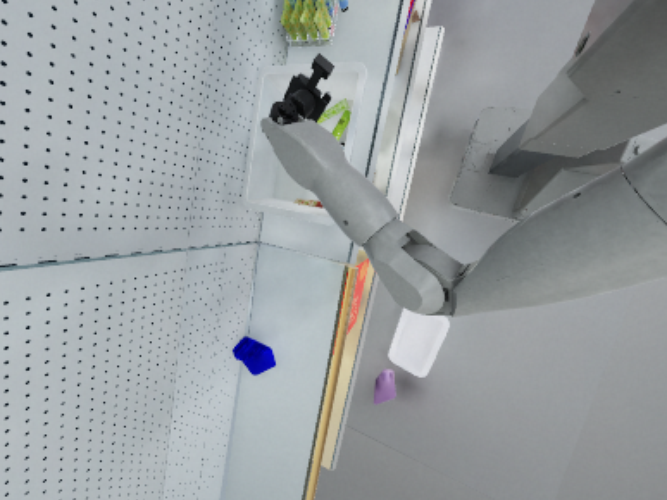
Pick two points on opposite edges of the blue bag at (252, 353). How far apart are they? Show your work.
Real size ≈ 15.2 cm
Opposite edges: (239, 341), (270, 368)
Size in pixels = √((270 − 239)² + (368 − 341)²) = 41 px
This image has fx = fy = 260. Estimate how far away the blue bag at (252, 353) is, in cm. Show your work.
Distance from the camera = focal length × real size / size in pixels = 260 × 15.2 / 41 = 96.4 cm
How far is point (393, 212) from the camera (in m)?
0.481
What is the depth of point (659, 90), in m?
0.414
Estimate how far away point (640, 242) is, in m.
0.238
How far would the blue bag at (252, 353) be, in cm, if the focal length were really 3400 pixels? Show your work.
Distance from the camera = focal length × real size / size in pixels = 3400 × 15.2 / 41 = 1260.5 cm
